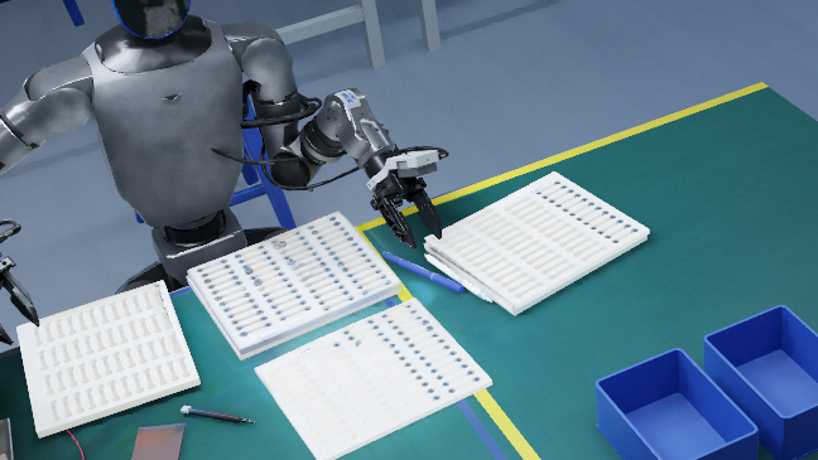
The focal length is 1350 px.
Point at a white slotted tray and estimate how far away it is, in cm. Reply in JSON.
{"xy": [378, 400], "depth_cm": 170.9}
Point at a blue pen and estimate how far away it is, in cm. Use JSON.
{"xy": [447, 282], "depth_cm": 188.0}
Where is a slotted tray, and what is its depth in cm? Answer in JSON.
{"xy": [577, 231], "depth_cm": 193.2}
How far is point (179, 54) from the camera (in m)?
1.824
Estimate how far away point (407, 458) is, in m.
1.633
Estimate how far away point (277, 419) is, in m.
1.712
